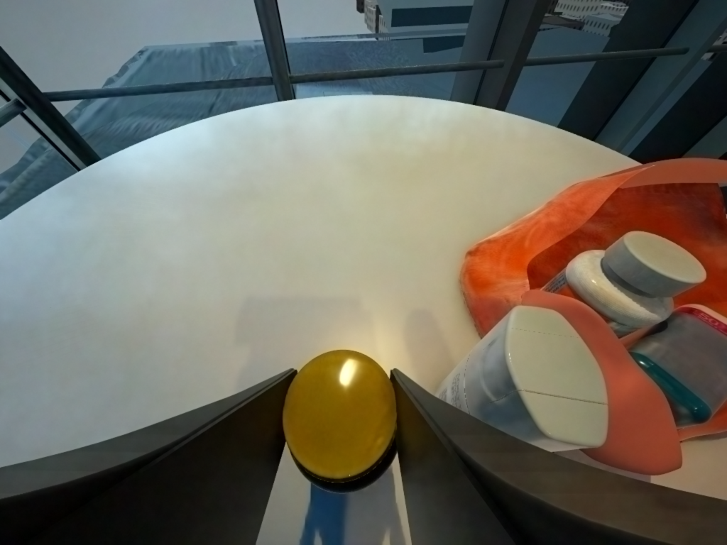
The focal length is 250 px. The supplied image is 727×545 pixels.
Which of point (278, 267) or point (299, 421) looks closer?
point (299, 421)

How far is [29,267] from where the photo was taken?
0.868 ft

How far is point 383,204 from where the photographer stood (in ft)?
1.07

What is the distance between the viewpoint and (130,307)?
0.768ft

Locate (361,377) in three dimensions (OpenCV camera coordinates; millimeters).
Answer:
(-1, 38, 90)

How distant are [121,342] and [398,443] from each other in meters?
0.26

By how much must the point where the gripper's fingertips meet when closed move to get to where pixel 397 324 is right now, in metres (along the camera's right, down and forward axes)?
(0.039, 0.003, 0.118)

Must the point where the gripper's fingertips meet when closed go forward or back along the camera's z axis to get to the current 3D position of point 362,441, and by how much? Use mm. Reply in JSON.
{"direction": "back", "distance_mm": 26}

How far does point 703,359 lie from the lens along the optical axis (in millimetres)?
136

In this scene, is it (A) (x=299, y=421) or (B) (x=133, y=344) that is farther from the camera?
(B) (x=133, y=344)

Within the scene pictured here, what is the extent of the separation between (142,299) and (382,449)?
274 mm

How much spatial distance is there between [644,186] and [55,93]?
65.16 inches

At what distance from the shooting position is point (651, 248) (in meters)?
0.14

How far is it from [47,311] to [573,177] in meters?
0.64

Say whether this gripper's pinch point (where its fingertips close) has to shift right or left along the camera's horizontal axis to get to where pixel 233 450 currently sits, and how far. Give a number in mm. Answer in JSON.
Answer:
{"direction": "left", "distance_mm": 20}

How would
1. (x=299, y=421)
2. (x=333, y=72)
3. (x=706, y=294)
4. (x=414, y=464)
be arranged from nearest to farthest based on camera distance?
(x=414, y=464) → (x=299, y=421) → (x=706, y=294) → (x=333, y=72)

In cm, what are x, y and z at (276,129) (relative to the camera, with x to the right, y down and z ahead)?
(-16.0, -26.3, 45.8)

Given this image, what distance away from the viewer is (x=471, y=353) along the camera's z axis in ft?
0.42

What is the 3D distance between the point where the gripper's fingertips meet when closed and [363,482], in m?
0.04

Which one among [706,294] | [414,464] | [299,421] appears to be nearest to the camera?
[414,464]

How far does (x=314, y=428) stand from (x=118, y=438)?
2.05 inches

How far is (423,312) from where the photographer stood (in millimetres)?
229

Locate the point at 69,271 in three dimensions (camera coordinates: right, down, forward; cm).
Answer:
(-30.7, -0.1, 26.1)

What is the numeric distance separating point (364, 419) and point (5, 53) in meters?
1.50

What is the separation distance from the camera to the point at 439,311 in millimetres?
229

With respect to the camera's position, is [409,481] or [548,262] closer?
[409,481]

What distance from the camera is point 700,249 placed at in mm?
215
